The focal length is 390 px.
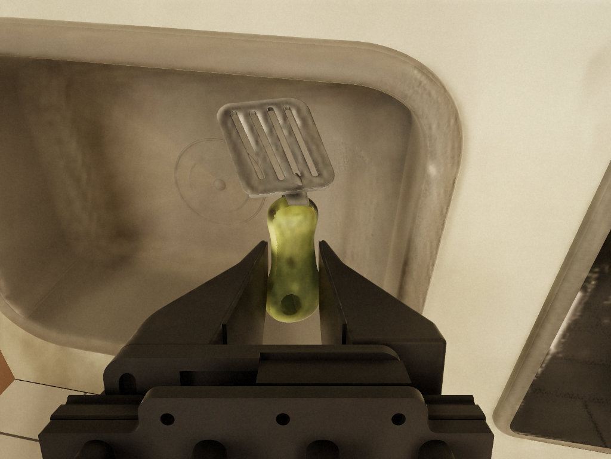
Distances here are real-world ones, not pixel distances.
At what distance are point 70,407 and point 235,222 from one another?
19.0 centimetres

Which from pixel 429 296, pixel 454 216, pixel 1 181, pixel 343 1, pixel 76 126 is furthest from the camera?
pixel 76 126

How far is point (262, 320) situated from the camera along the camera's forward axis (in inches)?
5.72

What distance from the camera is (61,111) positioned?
0.238 metres

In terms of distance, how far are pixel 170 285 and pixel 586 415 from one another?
25.0 cm

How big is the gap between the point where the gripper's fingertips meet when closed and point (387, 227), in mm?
89

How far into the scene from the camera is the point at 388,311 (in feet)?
0.321

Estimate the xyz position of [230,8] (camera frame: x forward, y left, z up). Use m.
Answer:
(0.135, 0.026, 0.076)

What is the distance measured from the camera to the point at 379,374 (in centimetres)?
7.6

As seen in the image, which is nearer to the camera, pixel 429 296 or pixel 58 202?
pixel 429 296

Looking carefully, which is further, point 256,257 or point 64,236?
point 64,236

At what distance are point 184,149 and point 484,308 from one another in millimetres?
186

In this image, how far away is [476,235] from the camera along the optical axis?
163mm

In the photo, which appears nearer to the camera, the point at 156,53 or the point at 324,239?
the point at 156,53

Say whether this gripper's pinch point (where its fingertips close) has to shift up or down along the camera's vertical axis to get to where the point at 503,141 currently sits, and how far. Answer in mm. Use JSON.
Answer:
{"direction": "up", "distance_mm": 42}

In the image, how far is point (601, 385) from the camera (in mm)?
187

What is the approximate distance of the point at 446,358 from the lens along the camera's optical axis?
20.1cm

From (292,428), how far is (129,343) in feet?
0.131

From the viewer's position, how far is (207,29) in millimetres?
140

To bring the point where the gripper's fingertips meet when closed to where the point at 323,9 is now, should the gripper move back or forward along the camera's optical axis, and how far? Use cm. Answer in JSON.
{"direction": "back", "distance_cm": 3.1}

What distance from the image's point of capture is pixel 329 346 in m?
0.082

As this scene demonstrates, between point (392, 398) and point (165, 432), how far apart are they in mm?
40

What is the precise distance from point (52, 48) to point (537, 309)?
0.225 meters

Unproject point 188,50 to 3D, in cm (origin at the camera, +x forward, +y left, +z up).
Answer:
(13.9, 4.1, 6.3)

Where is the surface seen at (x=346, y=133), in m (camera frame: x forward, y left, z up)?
(0.218, -0.023, 0.053)

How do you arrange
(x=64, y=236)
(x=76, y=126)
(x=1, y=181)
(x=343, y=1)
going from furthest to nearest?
(x=64, y=236)
(x=76, y=126)
(x=1, y=181)
(x=343, y=1)

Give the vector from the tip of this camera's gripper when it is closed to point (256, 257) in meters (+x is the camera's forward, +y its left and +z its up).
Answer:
(-0.024, 0.013, 0.001)
